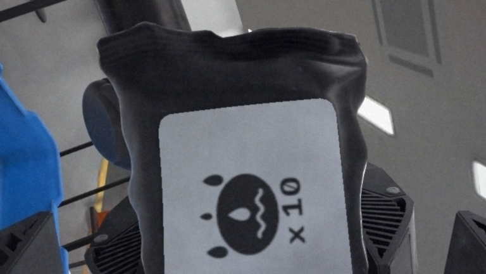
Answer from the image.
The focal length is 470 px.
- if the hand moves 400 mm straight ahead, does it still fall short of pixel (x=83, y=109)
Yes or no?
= no
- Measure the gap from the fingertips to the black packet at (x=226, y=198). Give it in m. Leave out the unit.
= 0.011
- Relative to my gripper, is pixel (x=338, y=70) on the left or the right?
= right
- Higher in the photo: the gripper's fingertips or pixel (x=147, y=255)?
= the gripper's fingertips
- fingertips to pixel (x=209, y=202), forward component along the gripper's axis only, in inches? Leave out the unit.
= 0.3
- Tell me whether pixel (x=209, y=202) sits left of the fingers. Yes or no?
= yes
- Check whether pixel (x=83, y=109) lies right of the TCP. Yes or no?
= no
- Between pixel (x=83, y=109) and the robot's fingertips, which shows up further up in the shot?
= pixel (x=83, y=109)
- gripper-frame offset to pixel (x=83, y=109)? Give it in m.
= left: 0.142, down: 0.065, forward: 0.277
